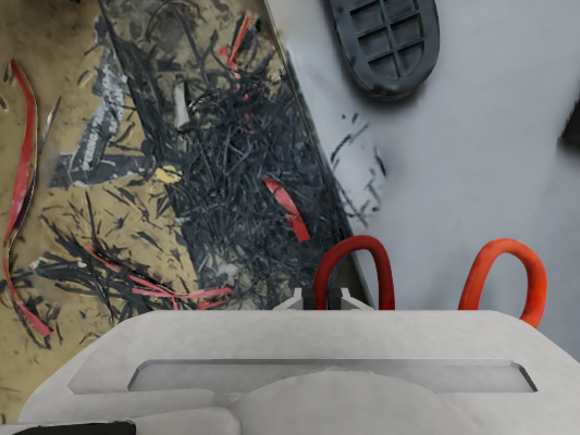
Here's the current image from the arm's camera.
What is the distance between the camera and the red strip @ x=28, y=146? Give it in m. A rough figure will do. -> That's 0.30 m.
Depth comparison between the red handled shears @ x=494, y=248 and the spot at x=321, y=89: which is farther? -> I'd go with the spot at x=321, y=89.
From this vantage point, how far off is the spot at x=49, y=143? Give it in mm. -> Somewhere near 300 mm.
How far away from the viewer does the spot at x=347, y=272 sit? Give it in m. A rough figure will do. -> Maybe 0.30 m.
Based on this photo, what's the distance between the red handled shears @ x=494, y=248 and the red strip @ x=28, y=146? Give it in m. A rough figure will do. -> I get 0.45 m.
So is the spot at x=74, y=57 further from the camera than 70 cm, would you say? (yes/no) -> no
